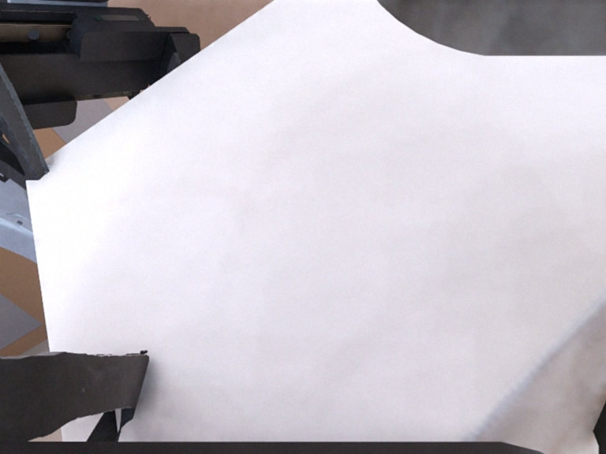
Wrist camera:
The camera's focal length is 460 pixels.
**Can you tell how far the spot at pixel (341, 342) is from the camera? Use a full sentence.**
The spot at pixel (341, 342) is at a depth of 79 millimetres.

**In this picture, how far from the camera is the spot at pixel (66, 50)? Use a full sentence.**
The distance between the lens and the spot at pixel (66, 50) is 273 millimetres.

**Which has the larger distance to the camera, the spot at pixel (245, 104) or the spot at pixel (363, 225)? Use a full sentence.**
As for the spot at pixel (245, 104) and the spot at pixel (363, 225), the farther away is the spot at pixel (245, 104).

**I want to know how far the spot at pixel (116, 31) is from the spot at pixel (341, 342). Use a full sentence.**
From the spot at pixel (116, 31) to the spot at pixel (341, 342) it is 253 millimetres.

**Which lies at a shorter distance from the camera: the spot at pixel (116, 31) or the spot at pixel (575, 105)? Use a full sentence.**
Looking at the spot at pixel (116, 31) and the spot at pixel (575, 105), the camera sits closer to the spot at pixel (575, 105).

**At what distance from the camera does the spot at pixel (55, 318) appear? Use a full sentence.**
The image puts the spot at pixel (55, 318) at a depth of 123 millimetres.

